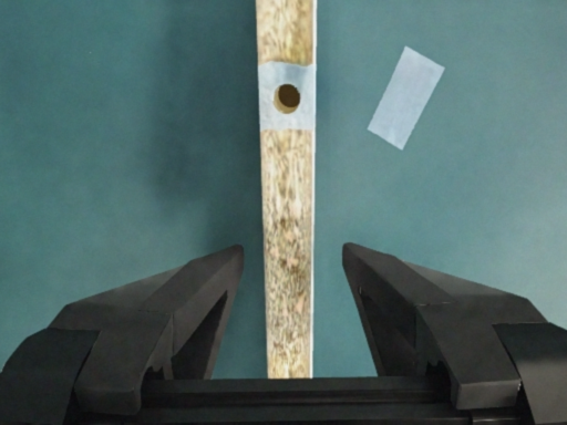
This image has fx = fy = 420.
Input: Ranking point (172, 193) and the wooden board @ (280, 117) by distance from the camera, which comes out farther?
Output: point (172, 193)
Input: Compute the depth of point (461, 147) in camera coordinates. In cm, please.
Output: 17.3 cm
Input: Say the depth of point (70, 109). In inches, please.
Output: 7.1 in
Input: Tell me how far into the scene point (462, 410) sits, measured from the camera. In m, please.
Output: 0.079 m
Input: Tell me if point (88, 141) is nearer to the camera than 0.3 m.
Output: yes
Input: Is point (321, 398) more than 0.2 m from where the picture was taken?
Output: no
